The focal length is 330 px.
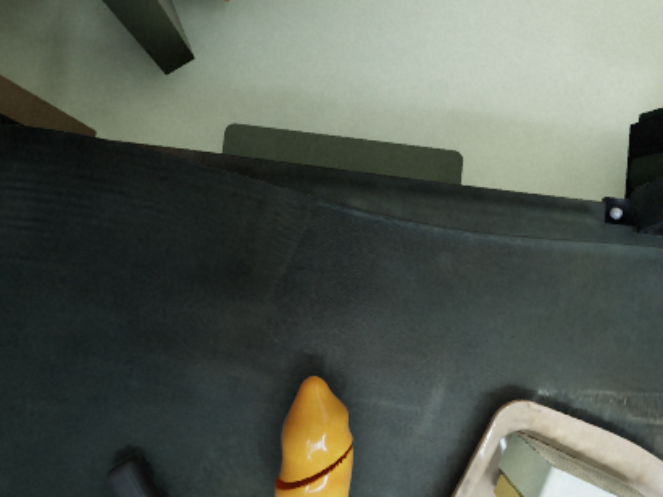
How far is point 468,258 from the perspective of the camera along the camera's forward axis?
187 millimetres

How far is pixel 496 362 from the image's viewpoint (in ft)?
0.600

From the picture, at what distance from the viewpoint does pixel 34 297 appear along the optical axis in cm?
18.6

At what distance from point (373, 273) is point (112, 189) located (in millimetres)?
154

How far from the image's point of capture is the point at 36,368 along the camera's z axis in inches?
7.22

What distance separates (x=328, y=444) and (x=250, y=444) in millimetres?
57

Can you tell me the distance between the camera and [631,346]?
18.3cm

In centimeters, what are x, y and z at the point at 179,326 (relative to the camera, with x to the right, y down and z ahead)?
(-8.3, 4.4, 18.5)

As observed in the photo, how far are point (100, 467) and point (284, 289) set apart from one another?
13.6 cm

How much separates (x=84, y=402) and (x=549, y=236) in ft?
0.909

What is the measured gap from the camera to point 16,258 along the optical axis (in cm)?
18.7

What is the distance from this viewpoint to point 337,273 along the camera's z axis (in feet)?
0.612

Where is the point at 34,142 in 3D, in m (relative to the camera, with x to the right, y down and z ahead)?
(-0.164, -0.058, 0.192)

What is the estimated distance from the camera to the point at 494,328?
18.4cm
